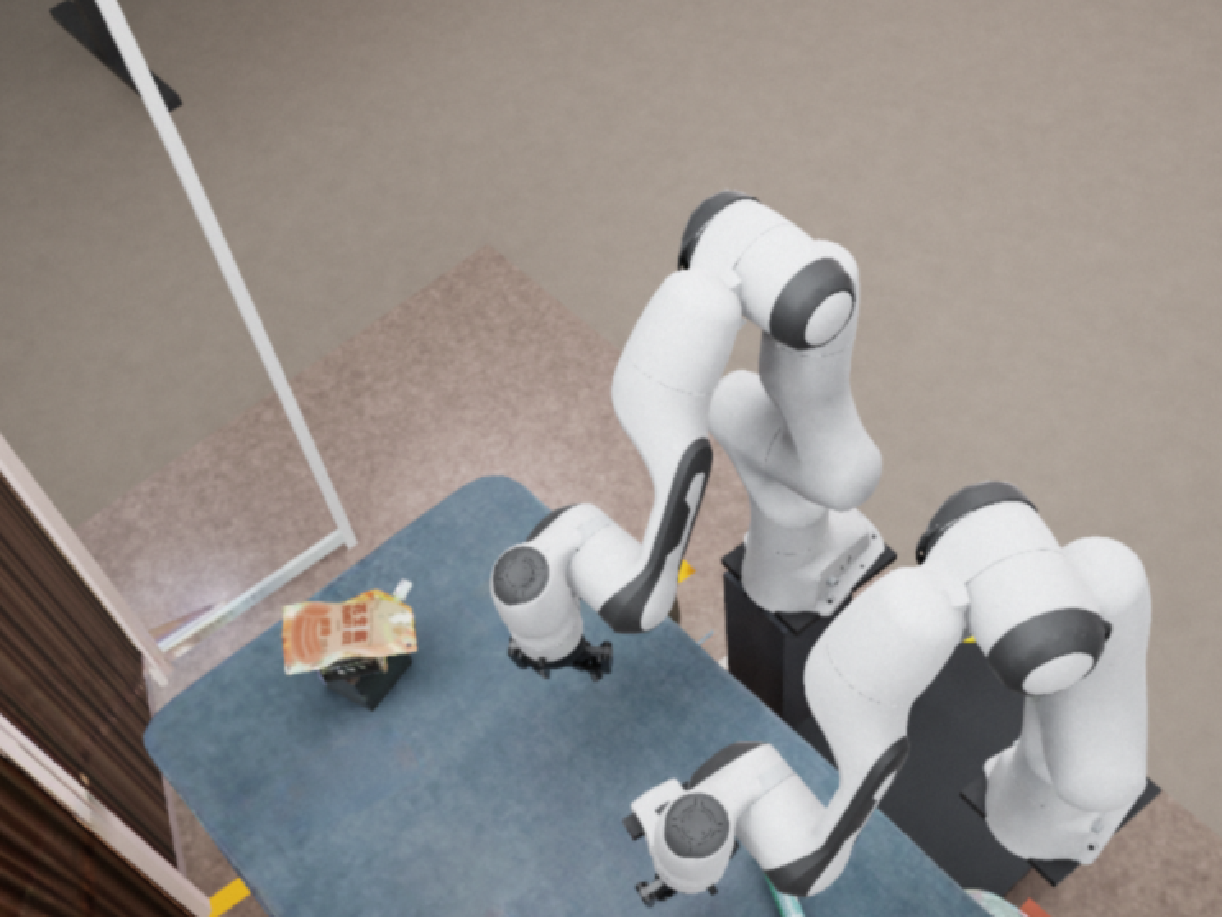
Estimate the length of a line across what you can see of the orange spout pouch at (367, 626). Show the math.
Actual size ~ 18.5 cm
Endpoints: (282, 641), (413, 618)
Size in the image = sqrt((413 - 282)**2 + (641 - 618)**2) = 133 px
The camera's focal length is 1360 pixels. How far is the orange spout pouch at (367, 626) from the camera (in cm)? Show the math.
Depth = focal length * actual size / size in the image = 1360 * 18.5 / 133 = 189.2 cm
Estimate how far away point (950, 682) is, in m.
2.59
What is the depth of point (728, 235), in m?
1.47
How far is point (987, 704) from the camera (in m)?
2.56
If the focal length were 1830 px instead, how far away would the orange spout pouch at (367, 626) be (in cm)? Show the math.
Depth = focal length * actual size / size in the image = 1830 * 18.5 / 133 = 254.5 cm
